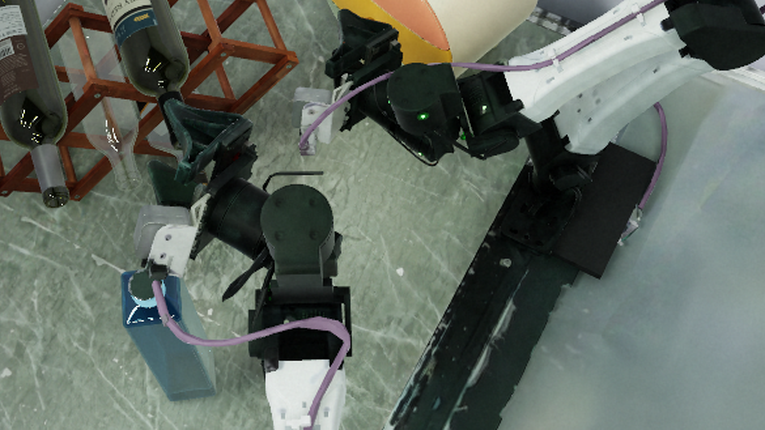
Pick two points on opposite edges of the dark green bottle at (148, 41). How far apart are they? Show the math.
Real span ≈ 7.3 cm
Edge pixels: (119, 52), (178, 30)
Apparent span = √((178 - 119)² + (52 - 30)²) = 63 px
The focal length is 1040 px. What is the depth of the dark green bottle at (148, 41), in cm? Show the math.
Distance from the camera = focal length · real span / apparent span = 1040 · 7.3 / 63 = 120.5 cm
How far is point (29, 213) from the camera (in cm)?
138.0
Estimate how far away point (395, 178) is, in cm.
137.3
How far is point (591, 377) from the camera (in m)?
1.23
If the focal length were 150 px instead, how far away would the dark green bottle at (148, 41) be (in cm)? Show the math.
Distance from the camera = focal length · real span / apparent span = 150 · 7.3 / 63 = 17.4 cm
